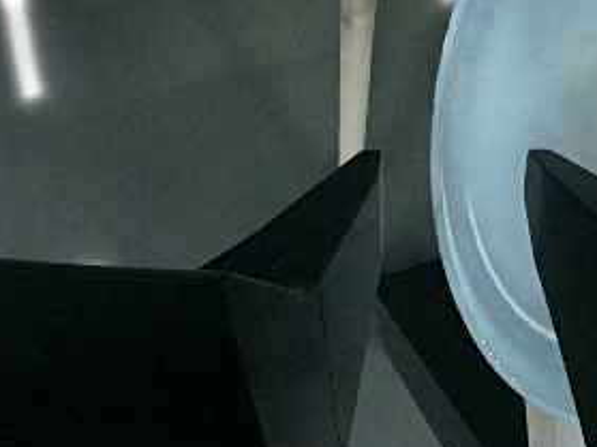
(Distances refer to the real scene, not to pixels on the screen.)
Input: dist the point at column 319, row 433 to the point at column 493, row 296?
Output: The direct distance between the point at column 319, row 433 and the point at column 493, row 296 works out to 3.6 inches.
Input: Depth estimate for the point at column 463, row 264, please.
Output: Relative to the camera, the point at column 463, row 264 sits at a depth of 5.4 inches.
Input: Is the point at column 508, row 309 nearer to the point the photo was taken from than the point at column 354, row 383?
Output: No
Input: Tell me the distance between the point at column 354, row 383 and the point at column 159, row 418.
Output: The point at column 354, row 383 and the point at column 159, row 418 are 1.7 inches apart.
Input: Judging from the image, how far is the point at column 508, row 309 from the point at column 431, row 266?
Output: The point at column 508, row 309 and the point at column 431, row 266 are 32.5 inches apart.
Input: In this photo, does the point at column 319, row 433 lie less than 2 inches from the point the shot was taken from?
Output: No
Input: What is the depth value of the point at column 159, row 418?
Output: The distance from the camera to the point at column 159, row 418 is 1.9 inches.
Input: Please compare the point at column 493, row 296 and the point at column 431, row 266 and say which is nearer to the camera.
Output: Depth-wise, of the point at column 493, row 296 and the point at column 431, row 266, the nearer is the point at column 493, row 296.
